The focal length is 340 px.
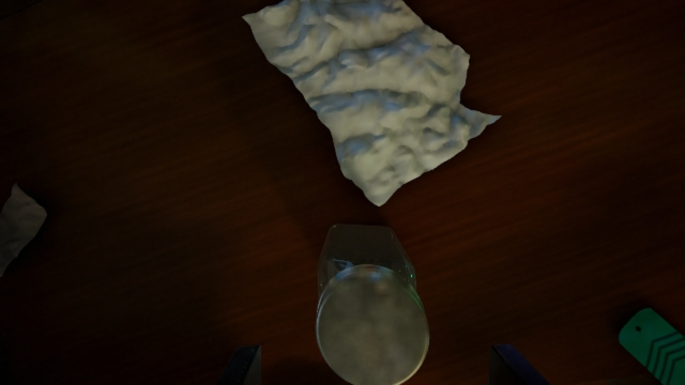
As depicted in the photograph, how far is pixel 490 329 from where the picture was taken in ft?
0.779

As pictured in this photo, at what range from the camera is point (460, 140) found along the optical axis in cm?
21.9

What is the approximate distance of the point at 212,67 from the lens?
0.229 metres

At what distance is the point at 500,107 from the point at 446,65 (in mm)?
47

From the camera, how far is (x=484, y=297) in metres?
0.236

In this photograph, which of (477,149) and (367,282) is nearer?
(367,282)

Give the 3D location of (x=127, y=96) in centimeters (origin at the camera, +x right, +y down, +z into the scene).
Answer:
(-14.6, -6.5, 23.0)

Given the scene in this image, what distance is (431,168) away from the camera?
222mm

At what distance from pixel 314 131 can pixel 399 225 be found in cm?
8.7

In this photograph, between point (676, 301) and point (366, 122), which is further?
point (676, 301)

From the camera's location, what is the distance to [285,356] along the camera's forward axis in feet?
0.784

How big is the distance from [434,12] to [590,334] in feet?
0.809

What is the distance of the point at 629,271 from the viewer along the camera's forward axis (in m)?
0.235

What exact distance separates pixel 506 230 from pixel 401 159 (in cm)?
9.0

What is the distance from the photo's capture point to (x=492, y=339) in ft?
0.780

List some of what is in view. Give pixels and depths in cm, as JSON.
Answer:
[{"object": "white crumpled paper towel", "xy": [396, 106], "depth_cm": 20.7}]

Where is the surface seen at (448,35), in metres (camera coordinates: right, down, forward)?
(0.071, -0.105, 0.227)

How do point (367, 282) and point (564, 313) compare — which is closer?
point (367, 282)
